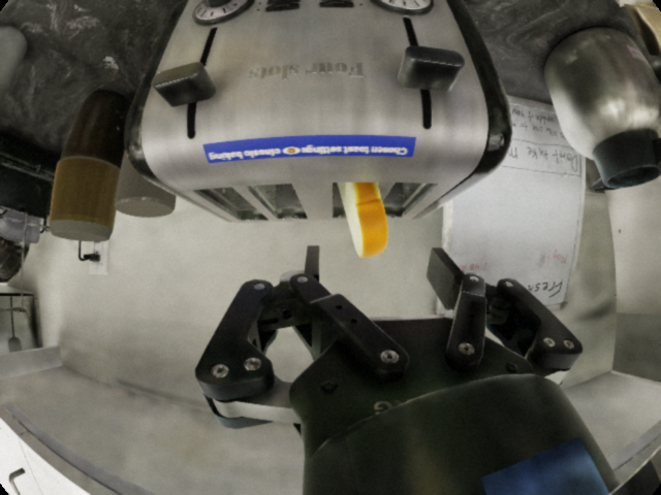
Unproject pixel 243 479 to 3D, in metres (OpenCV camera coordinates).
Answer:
(-0.106, 0.282, 0.246)

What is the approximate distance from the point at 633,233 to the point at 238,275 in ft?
2.175

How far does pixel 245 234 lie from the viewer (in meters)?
0.452

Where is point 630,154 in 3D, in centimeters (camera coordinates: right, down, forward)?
(30.9, -9.6, 15.5)

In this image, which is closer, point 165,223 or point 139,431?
point 139,431

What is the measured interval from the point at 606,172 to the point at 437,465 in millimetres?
354

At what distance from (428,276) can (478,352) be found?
0.320 feet

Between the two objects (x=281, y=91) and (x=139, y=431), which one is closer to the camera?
(x=281, y=91)

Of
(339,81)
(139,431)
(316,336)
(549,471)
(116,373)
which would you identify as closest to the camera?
(549,471)

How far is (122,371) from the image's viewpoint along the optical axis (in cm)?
43.9

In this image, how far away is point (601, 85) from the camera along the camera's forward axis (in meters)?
0.151

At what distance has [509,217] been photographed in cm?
35.8

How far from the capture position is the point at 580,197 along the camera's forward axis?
0.337 metres

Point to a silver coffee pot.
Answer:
[594, 117]

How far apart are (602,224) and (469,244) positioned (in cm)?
40.1

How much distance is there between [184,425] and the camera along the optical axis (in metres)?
0.355

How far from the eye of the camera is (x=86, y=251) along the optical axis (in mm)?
477

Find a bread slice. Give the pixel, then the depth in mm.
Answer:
(375,226), 214 mm

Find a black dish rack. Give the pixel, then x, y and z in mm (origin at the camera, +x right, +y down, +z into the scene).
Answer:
(30, 173), at (-598, -147, 311)

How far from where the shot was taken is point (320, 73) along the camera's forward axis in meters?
0.143
